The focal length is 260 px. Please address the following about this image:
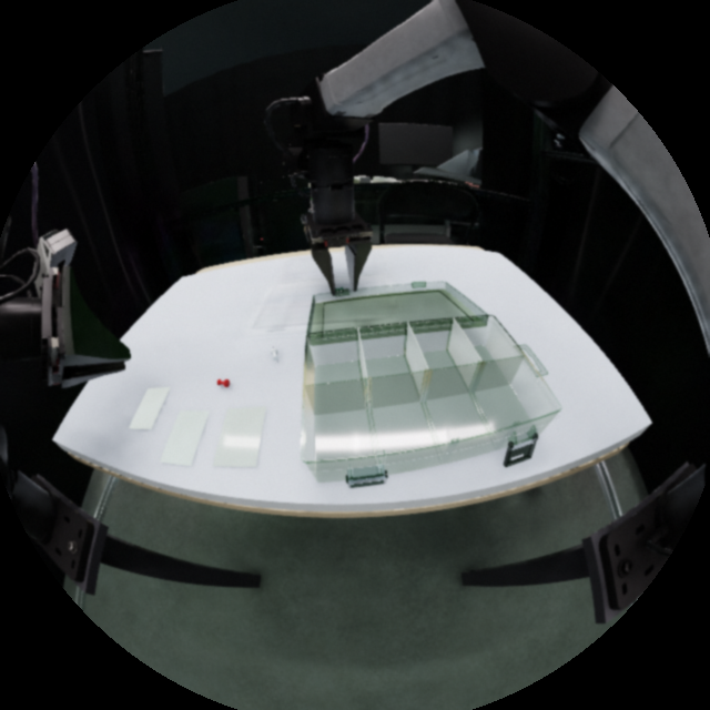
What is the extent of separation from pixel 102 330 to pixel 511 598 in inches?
40.50

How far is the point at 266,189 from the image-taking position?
1654 mm

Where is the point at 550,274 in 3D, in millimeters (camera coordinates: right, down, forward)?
(1158, -476, 1164)

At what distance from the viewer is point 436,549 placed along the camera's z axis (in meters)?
0.569

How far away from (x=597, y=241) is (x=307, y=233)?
1282 mm

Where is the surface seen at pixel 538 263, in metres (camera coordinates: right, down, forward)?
(1.114, -0.555, 1.218)

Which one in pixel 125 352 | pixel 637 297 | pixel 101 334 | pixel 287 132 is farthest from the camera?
pixel 287 132

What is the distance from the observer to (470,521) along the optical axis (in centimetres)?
61.6

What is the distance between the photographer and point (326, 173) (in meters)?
0.251

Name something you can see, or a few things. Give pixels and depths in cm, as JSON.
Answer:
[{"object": "divider", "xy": [183, 426], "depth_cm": 20.7}, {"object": "compartment storage box", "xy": [437, 418], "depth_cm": 20.3}]

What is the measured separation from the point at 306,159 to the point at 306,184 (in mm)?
1456

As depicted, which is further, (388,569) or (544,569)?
(388,569)

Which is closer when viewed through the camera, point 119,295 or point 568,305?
point 119,295

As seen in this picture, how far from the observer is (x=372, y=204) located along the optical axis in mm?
1831

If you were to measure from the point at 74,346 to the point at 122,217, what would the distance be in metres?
1.584

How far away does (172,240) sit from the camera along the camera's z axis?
111.2cm

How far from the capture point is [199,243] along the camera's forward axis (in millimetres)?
1399

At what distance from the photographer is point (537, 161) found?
78.1 centimetres
